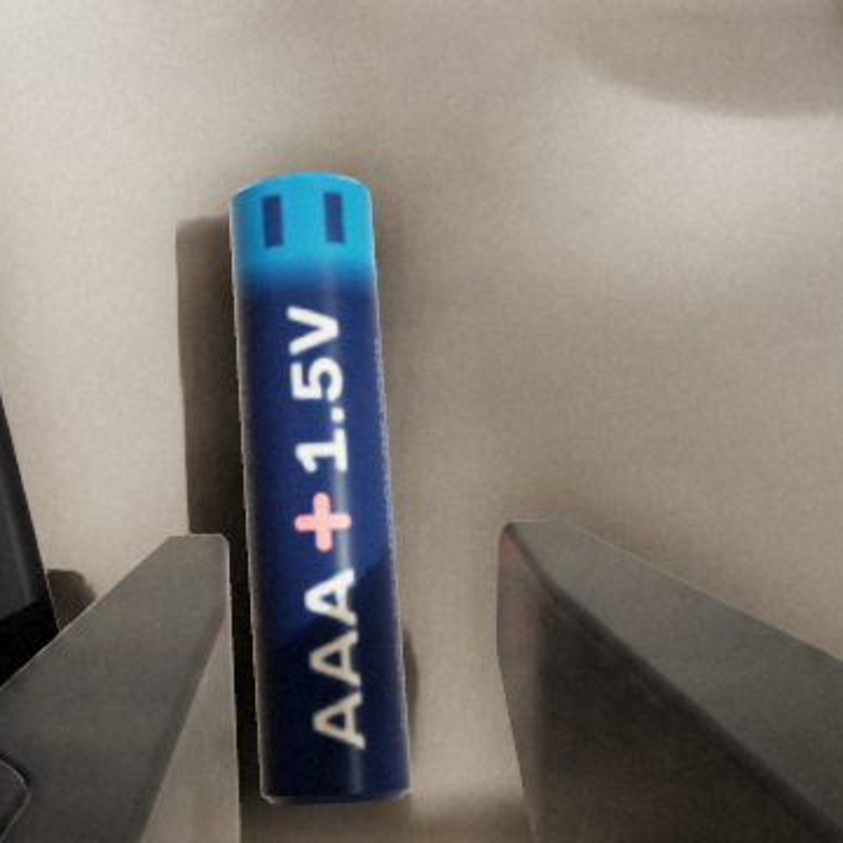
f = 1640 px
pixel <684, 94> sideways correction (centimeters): right: 2.9
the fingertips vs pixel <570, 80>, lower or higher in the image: lower
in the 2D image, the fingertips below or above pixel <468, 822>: above
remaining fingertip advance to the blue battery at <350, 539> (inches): 0.2
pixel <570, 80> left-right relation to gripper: right
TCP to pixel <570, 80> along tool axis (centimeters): 3.5
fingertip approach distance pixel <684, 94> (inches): 1.3
